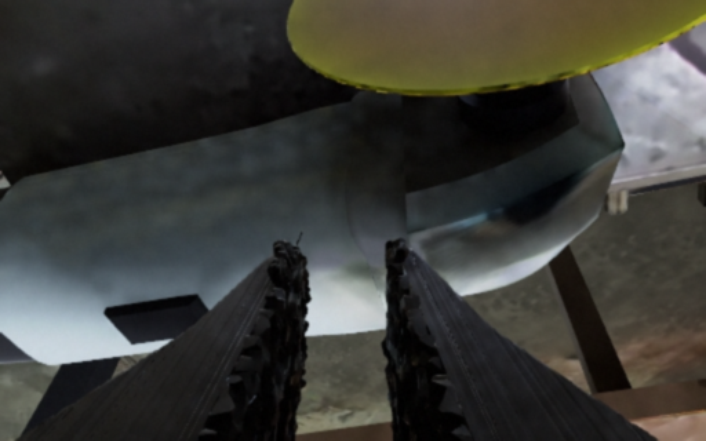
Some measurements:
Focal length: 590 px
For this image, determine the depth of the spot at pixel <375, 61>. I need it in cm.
It's 11.4 cm away.
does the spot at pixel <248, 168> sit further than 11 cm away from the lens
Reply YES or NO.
YES
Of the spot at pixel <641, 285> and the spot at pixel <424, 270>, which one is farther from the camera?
That would be the spot at pixel <641, 285>.
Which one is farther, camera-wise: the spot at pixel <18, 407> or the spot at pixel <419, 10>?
The spot at pixel <18, 407> is farther.
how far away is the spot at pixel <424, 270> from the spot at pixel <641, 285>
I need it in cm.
My estimate is 145.2 cm.
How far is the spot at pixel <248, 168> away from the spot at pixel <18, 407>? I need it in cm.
Estimated: 187.5 cm.
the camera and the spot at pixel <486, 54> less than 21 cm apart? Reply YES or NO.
YES
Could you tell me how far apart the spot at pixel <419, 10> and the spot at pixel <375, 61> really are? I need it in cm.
They're about 2.0 cm apart.
